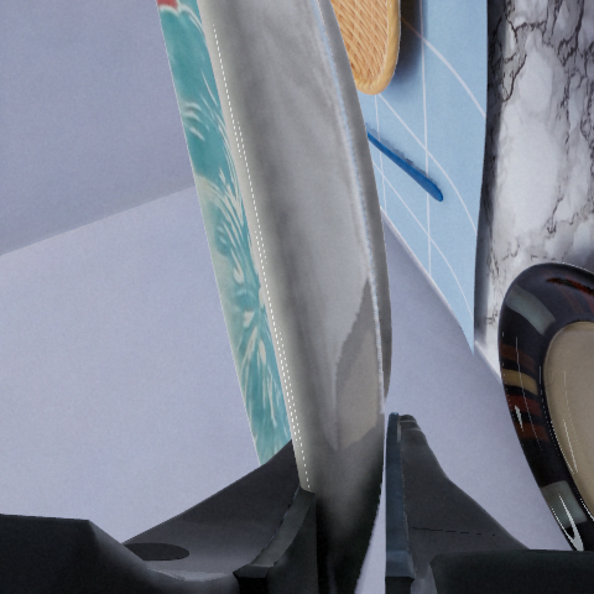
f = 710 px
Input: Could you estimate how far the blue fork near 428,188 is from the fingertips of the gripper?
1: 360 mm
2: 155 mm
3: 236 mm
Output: 1: 360 mm
